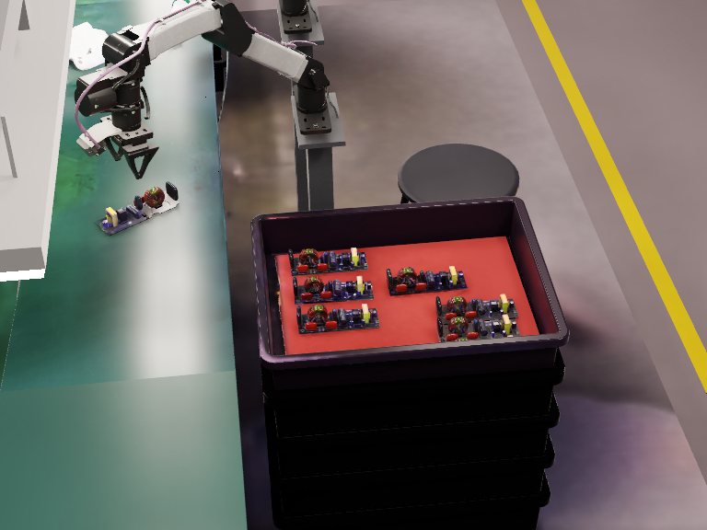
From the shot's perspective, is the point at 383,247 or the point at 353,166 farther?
the point at 353,166

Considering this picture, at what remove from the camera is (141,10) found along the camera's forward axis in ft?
11.35

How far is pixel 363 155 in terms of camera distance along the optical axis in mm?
4258

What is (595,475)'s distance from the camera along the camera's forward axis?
3.18 meters

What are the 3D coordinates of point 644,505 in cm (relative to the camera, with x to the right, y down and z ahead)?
(67.8, 56.0, 310.0)

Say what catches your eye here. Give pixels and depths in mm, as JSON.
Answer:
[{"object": "circuit board", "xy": [153, 203], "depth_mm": 2750}]

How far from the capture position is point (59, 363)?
94.54 inches

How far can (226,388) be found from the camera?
234.5 cm

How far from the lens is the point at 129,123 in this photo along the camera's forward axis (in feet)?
8.50

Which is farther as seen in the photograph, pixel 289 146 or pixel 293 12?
pixel 289 146

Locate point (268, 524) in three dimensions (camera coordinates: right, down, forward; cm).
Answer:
(-19.6, 59.9, 307.0)

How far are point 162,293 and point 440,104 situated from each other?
213.7 cm

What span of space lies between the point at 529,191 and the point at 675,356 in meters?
0.81

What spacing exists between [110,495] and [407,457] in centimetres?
86.3

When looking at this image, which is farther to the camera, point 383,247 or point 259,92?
point 259,92

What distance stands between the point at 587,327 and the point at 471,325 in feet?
2.88

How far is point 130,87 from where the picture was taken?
8.362 ft

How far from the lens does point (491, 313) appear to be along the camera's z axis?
9.251ft
